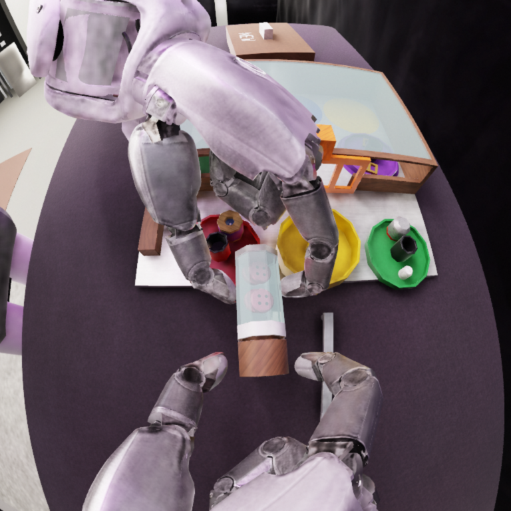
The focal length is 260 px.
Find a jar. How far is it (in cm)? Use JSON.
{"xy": [250, 275], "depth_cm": 16.4}
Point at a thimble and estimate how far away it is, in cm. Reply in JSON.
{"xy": [400, 227], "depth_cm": 22.1}
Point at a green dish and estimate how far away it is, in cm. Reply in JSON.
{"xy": [412, 259], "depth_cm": 23.2}
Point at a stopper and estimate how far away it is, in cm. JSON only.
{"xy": [253, 356], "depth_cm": 14.0}
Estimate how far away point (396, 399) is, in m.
0.19
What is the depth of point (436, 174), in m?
0.29
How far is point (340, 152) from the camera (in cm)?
21.3
